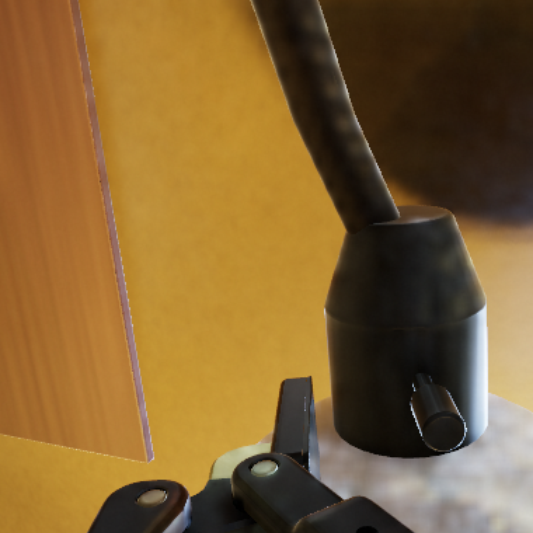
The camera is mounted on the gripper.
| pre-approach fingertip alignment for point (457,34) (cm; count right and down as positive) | 4.8, -10.2 |
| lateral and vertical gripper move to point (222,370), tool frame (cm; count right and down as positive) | -10.8, 14.5 |
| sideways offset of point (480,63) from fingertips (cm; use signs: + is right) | 6.1 |
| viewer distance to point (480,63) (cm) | 39.2 |
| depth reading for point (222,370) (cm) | 54.1 |
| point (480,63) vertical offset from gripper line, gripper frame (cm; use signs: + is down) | -8.6 |
